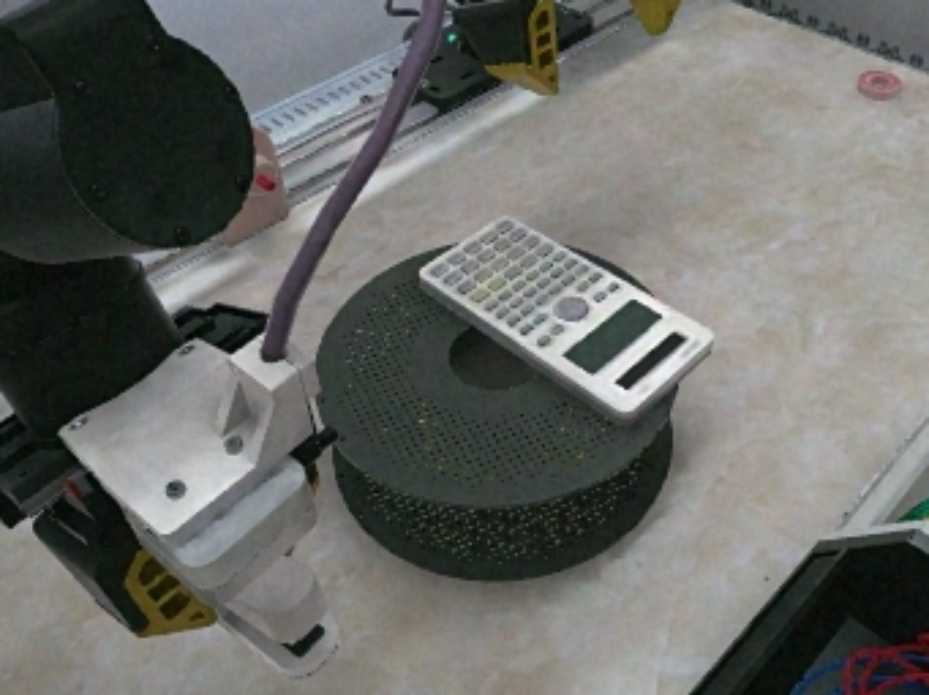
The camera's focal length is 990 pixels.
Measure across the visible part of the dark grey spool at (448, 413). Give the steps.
Real size ≈ 20.0 cm
Opposite edges: (324, 332), (629, 531)
Size in the image = √((629 - 324)² + (531 - 332)²) = 364 px
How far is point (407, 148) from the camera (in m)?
0.812
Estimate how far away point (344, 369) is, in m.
0.536
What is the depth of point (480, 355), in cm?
58.1
